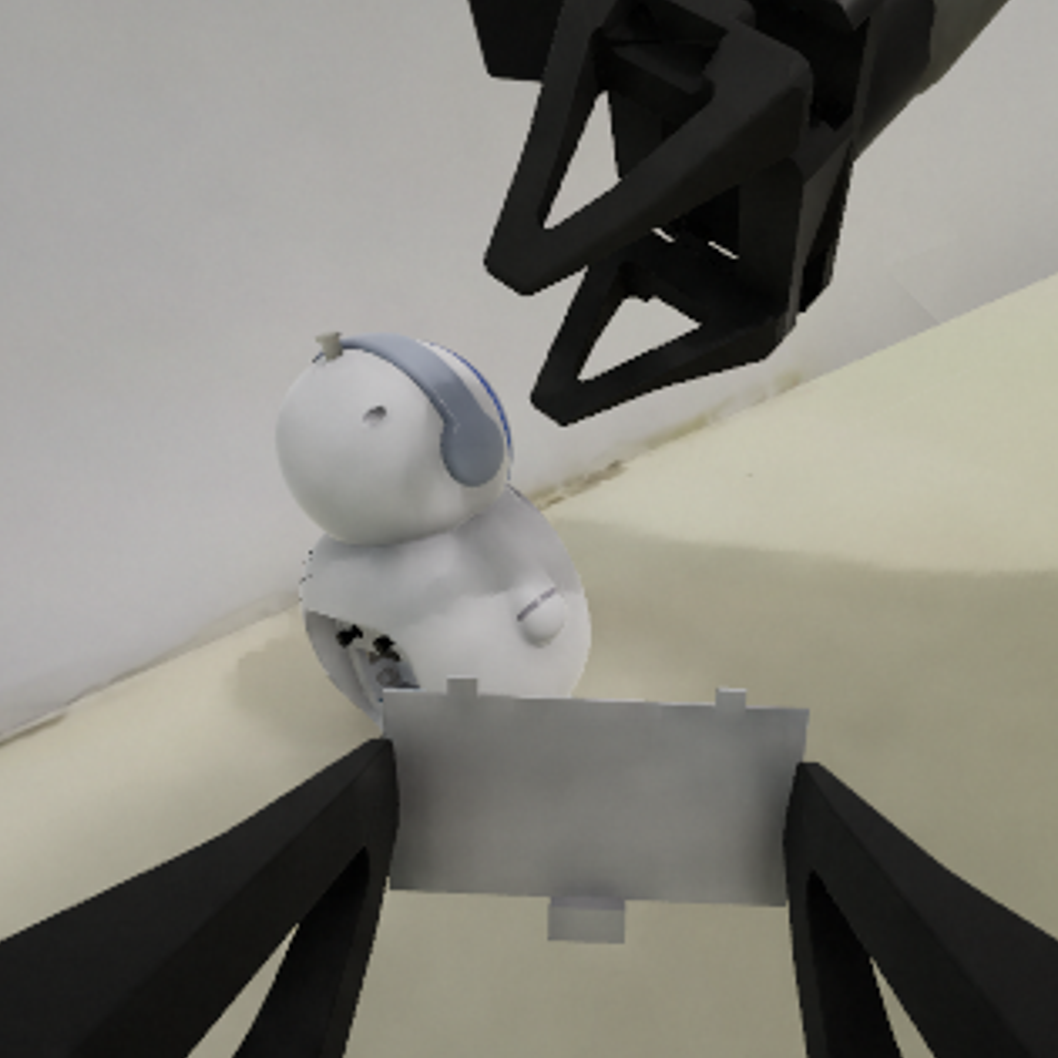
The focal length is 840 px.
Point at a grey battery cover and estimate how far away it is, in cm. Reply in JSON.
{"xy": [555, 801], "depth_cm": 11.8}
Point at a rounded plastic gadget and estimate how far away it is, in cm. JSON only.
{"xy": [411, 592], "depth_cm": 32.1}
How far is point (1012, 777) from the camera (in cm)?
31.4
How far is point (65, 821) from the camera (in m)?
0.419
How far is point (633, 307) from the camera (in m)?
0.641
